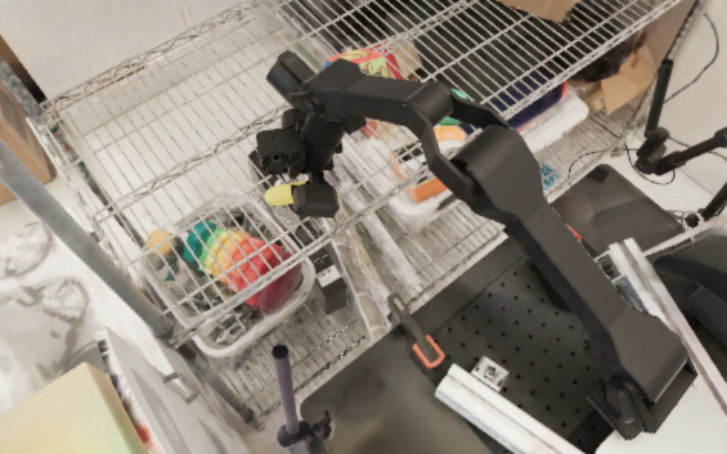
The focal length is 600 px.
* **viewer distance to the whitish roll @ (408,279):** 58.3 inches
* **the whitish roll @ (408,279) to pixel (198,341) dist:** 19.9 inches
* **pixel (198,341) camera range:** 52.8 inches
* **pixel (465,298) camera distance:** 33.3 inches
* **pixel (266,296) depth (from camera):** 51.1 inches
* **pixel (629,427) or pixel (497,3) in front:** pixel (629,427)
